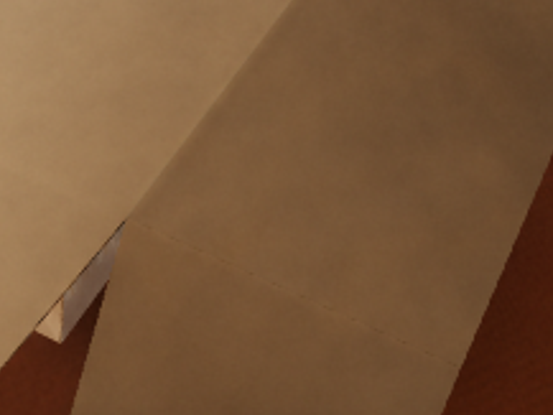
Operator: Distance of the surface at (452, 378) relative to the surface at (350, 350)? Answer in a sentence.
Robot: It comes to 1.0 cm.
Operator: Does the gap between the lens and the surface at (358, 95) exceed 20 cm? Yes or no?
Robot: no
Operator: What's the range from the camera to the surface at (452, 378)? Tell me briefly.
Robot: About 9.4 cm.
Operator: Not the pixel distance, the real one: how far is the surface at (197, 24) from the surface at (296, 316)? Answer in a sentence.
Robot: The distance is about 3.6 cm.
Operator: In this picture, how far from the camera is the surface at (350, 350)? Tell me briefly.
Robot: Estimated at 9.2 cm.
